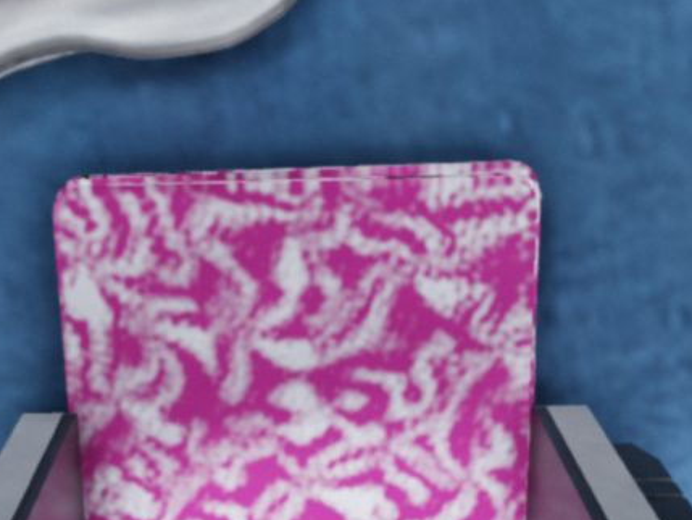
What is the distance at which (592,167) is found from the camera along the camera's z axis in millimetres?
152

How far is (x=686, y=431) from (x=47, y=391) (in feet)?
0.273

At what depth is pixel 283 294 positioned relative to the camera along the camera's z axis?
14.8 cm

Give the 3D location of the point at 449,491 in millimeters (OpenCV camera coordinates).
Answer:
(13, 29, 155)

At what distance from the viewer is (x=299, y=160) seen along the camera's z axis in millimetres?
151

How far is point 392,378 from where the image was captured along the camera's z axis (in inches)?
5.95

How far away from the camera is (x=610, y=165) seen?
15.2 cm

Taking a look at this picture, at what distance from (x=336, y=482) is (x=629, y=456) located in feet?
0.118

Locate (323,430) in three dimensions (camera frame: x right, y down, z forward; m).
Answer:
(-0.003, 0.021, 0.152)

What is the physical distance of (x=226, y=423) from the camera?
15.2cm

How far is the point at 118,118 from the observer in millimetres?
149

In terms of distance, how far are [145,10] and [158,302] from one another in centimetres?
3.4

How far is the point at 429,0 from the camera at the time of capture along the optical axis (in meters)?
0.146
